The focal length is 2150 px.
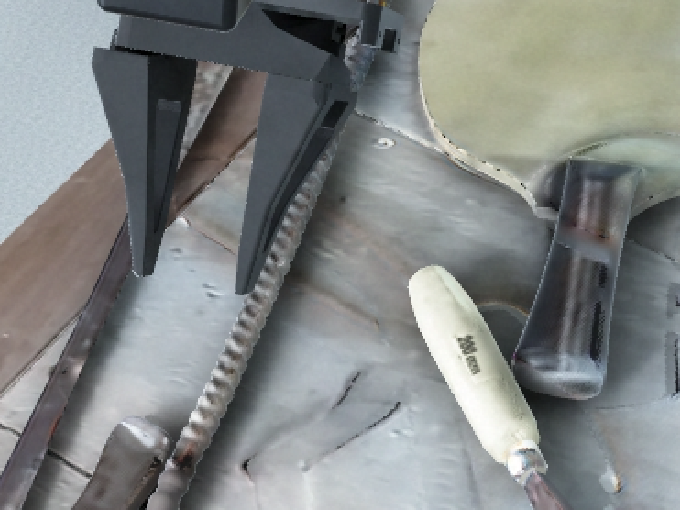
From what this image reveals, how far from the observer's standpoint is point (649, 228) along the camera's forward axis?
0.830 metres

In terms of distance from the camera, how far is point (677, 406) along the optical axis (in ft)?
2.537

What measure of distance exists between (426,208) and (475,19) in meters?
0.101

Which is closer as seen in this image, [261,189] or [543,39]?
[261,189]

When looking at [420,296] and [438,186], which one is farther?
[438,186]

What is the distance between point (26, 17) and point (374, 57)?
56.28 inches

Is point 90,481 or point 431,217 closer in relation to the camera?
point 90,481

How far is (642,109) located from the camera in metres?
0.855

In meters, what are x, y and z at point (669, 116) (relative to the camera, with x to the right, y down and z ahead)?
(0.131, -0.055, 0.853)

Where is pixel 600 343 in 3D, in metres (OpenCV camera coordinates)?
(0.092, 0.031, 0.760)

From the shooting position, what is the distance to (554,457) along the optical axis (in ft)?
2.487

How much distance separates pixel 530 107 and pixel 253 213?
19.2 cm

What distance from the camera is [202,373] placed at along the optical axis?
782 millimetres

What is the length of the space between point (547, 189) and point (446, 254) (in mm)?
46

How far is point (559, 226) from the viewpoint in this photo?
2.633 ft

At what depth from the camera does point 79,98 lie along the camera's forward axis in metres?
2.190

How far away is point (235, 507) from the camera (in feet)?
2.439
